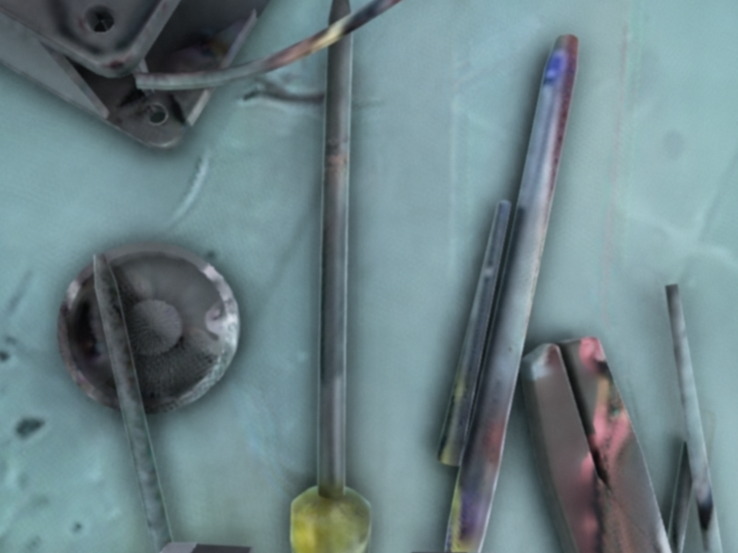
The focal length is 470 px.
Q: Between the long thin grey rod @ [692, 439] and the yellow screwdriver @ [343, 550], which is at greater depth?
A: Between the long thin grey rod @ [692, 439] and the yellow screwdriver @ [343, 550], the greater distance from the camera belongs to the long thin grey rod.
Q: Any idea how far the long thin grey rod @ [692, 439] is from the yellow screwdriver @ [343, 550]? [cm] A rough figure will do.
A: The yellow screwdriver @ [343, 550] lies at a distance from the long thin grey rod @ [692, 439] of about 9 centimeters.
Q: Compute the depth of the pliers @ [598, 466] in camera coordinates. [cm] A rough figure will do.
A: In camera coordinates, the pliers @ [598, 466] has a depth of 12 centimeters.
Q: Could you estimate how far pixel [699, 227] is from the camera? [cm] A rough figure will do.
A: The camera is separated from pixel [699, 227] by 14 centimeters.
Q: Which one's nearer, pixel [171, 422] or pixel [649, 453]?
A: Looking at pixel [171, 422] and pixel [649, 453], the camera sits closer to pixel [171, 422].
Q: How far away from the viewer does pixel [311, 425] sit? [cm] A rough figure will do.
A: The distance from the camera to pixel [311, 425] is 11 centimeters.
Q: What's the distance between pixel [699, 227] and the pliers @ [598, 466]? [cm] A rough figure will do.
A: In the real scene, pixel [699, 227] and the pliers @ [598, 466] are separated by 7 centimeters, point to point.
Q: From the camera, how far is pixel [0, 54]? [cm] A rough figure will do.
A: The distance between the lens and pixel [0, 54] is 10 centimeters.
